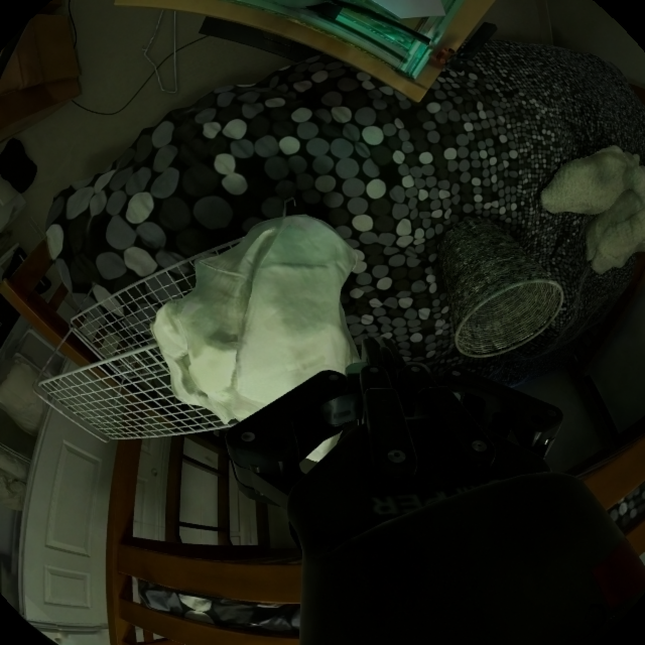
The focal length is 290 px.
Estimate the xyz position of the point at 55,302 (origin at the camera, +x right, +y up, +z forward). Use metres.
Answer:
(-0.773, 0.057, 0.589)

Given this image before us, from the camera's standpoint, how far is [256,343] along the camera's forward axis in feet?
0.904

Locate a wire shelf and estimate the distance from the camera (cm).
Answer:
(142, 436), 52.9 cm

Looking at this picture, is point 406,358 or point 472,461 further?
point 406,358

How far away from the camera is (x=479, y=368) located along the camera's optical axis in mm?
1175

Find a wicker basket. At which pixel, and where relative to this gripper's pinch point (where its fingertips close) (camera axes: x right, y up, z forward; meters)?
(512,263), offset (0.345, 0.135, 0.311)

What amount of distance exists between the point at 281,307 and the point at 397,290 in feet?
1.873

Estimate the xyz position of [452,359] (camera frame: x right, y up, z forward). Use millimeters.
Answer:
(536, -152, 1113)

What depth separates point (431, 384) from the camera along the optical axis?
0.111m

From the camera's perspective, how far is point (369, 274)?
0.738 m

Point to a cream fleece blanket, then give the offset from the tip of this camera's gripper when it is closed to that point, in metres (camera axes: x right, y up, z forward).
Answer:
(622, 226), offset (0.921, 0.324, 0.357)

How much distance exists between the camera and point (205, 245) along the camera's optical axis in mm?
613

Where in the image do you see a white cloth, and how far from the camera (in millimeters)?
(253, 295), 277 millimeters

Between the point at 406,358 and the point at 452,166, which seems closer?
the point at 452,166

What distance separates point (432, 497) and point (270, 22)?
589 millimetres

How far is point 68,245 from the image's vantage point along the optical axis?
22.24 inches

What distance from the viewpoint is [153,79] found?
0.768 metres

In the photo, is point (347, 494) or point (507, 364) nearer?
point (347, 494)

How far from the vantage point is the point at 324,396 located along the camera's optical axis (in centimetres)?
10.8

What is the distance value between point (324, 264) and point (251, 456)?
25.9cm

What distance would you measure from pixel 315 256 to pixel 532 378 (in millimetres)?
1708
